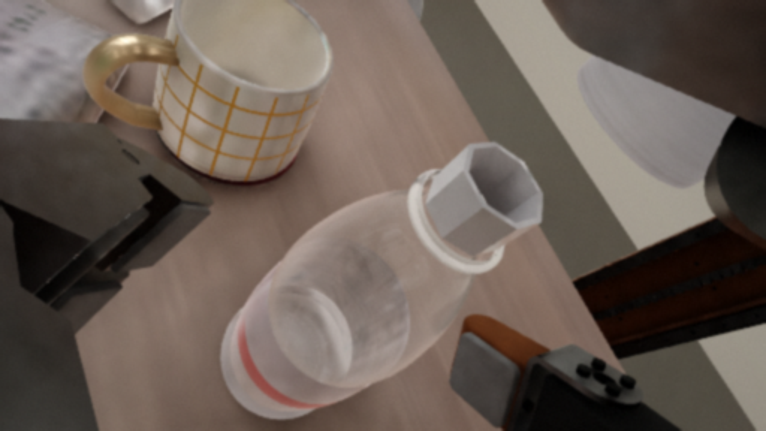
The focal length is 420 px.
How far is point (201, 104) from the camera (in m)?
0.209
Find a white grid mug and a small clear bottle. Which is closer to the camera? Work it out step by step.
White grid mug: at (255, 126), depth ~ 21.8 cm
Small clear bottle: at (277, 353), depth ~ 14.5 cm
Compare the depths: 14.5 < 21.8
Closer to the camera: small clear bottle
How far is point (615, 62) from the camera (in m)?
0.036
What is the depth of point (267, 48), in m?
0.273
